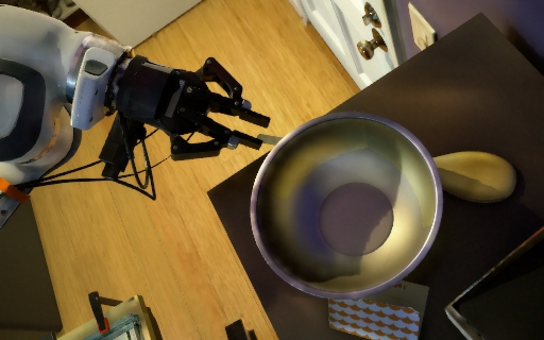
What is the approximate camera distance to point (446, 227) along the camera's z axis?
0.576 metres

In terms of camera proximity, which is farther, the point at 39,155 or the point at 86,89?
the point at 39,155

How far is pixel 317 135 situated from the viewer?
602 millimetres

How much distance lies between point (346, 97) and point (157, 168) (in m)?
0.945

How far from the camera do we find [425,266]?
570mm

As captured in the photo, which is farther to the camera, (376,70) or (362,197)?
(376,70)

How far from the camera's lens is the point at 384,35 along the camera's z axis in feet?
4.194

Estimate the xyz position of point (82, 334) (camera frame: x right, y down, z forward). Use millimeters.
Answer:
(-496, 429, 1407)

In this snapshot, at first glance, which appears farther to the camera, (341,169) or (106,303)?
(106,303)

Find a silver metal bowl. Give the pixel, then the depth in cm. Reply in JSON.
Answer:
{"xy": [362, 225], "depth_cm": 60.5}

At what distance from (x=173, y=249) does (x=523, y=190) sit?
6.468 ft

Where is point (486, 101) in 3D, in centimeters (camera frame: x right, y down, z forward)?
(24.2, -7.7, 60.8)

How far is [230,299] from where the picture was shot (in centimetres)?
221.0

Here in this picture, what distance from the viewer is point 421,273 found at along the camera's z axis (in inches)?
22.40

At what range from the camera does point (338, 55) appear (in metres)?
2.319

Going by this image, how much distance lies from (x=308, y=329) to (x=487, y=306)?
201mm

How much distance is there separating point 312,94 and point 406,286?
1.895 metres

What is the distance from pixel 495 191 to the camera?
1.845ft
